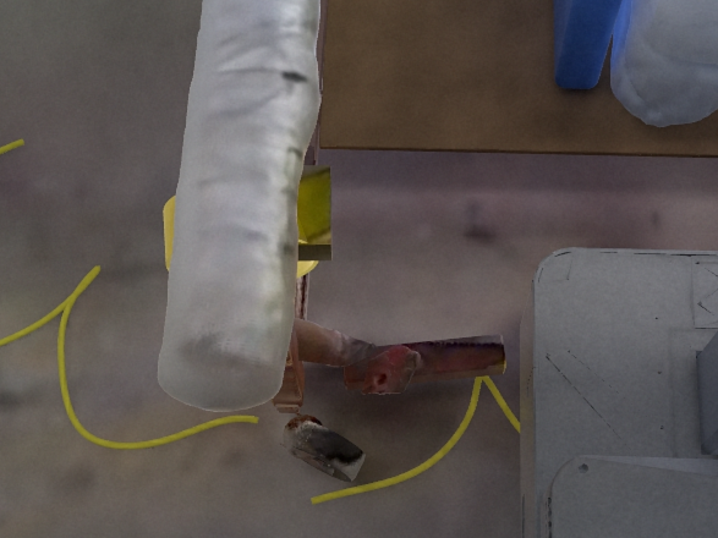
| the wrapped cylinder at pixel (253,248) depth value | 0.87m |
| d(the wrapped cylinder at pixel (253,248), the spot at (456,116)) | 0.87m |
| the spot at (199,339) depth from viewpoint | 0.84m |
| straight-line distance the spot at (537,9) to the spot at (626,356) | 0.57m |
| dist the spot at (199,339) to the spot at (658,48) | 0.85m |
